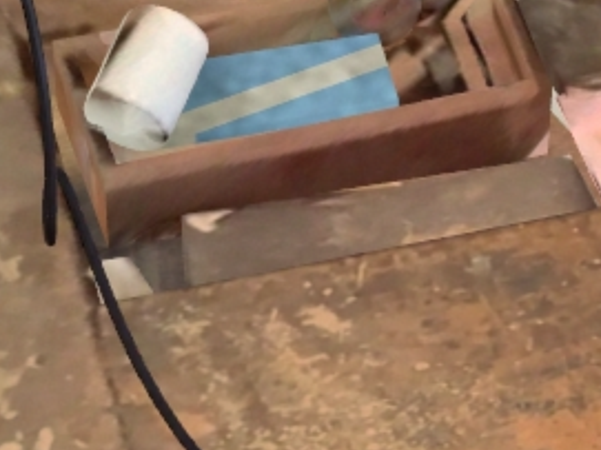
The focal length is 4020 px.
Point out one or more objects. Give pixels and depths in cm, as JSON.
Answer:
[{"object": "black cord", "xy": [47, 227], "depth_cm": 229.4}, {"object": "white roll", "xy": [174, 60], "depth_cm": 234.5}]

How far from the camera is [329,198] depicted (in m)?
2.366

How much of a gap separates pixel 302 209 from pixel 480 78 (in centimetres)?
14.8

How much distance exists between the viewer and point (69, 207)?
230.1cm

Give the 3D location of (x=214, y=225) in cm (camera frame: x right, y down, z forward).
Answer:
(-5.0, 0.0, 235.3)

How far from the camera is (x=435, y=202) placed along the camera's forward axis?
2.364 metres

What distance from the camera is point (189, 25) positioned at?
7.736 feet

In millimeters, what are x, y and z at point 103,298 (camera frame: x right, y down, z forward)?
(-110, 41, 2257)

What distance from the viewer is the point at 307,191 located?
2391mm

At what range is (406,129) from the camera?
2371 millimetres

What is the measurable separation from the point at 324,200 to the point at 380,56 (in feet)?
0.327

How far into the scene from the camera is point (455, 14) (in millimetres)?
2451

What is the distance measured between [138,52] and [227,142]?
7.4 cm

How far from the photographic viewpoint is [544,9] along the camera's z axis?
2448mm

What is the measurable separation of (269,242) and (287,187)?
50mm
